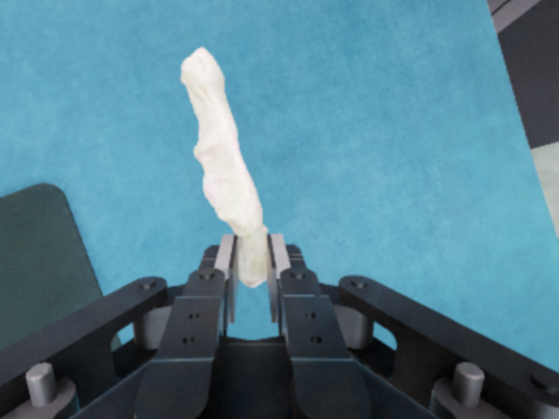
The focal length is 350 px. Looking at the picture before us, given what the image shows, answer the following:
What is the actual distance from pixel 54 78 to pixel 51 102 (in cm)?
1.8

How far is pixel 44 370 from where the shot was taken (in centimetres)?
7.0

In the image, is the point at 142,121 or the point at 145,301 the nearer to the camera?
the point at 145,301

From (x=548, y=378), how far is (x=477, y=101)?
0.240m

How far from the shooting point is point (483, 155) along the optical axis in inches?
10.45

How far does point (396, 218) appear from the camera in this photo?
0.258m

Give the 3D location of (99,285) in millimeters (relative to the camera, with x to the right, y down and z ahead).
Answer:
(-127, 54, 236)

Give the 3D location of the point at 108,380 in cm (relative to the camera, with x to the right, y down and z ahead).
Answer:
(-4.6, 4.6, 9.0)

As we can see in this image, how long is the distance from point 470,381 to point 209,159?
117 mm

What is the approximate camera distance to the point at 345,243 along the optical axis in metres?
0.254

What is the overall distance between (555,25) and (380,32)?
0.737 feet

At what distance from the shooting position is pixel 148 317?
10.2cm

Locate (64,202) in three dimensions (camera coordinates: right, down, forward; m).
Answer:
(-0.152, -0.005, 0.234)

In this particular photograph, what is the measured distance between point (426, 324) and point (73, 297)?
23.1 centimetres

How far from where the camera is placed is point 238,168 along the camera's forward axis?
145mm

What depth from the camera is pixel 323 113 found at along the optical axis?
25.6cm

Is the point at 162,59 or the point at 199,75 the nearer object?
the point at 199,75

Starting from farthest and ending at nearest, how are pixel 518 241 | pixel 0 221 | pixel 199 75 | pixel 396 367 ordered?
1. pixel 518 241
2. pixel 0 221
3. pixel 199 75
4. pixel 396 367

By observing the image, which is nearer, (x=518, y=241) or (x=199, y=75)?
(x=199, y=75)

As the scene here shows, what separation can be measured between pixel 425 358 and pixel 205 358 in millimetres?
54

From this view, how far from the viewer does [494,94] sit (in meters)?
0.268

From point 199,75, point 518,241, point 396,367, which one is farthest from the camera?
point 518,241

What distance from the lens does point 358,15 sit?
0.859 ft
